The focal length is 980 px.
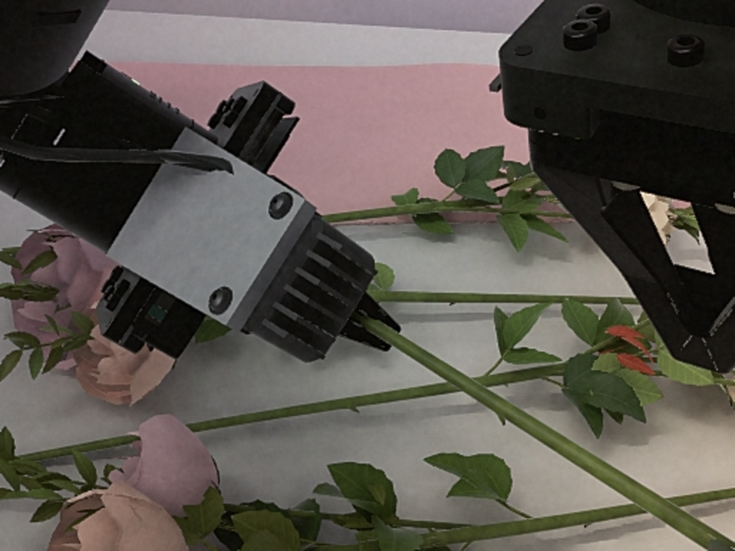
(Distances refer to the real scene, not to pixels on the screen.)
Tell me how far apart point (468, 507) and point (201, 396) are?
152 millimetres

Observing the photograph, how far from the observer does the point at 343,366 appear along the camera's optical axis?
564 millimetres

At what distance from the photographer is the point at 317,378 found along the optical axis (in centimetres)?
55.2

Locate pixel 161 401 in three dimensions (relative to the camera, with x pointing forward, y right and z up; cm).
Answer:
(51.6, -10.8, -6.6)

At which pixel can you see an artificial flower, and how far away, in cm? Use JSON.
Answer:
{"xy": [658, 505], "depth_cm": 31.2}

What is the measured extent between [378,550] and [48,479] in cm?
14.5

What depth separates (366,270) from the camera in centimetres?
26.9

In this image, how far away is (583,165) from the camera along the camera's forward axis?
0.642 ft

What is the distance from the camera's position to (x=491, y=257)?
685 millimetres

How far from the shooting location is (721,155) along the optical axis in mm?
176

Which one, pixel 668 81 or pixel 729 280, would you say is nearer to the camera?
pixel 668 81

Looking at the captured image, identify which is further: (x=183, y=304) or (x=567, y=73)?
(x=183, y=304)

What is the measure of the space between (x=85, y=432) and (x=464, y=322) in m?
0.24

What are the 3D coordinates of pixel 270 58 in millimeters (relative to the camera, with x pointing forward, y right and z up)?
(898, -88, 199)

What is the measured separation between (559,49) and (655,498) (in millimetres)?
187

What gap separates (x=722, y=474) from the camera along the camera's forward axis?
1.782ft

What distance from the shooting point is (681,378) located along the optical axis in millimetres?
551
